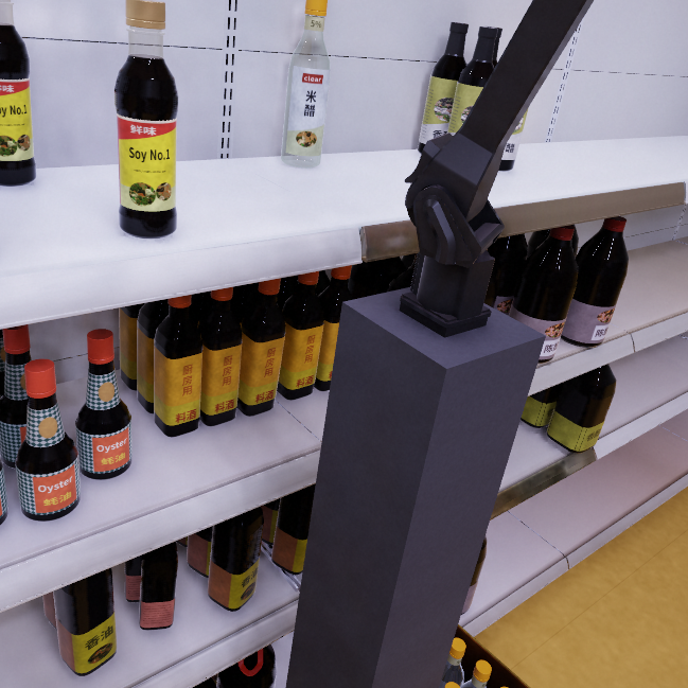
### What's the as-the-crow-flies distance from the oyster sauce bottle near (x=108, y=444) to the clear vinegar bottle near (x=296, y=153)? Give it in inches.
21.2 in

### Am I right that the clear vinegar bottle near (x=296, y=153) is closer to the camera than the soy bottle near (x=138, y=93), or not? (Y/N)
N

### I'd like to know how much farther the surface at (x=264, y=182) is than the surface at (x=17, y=9) from where the camera is. Give it in inches.
7.2 in

### How far does the camera sit from the oyster sauce bottle near (x=108, y=444)? Give it in inches.
34.1 in

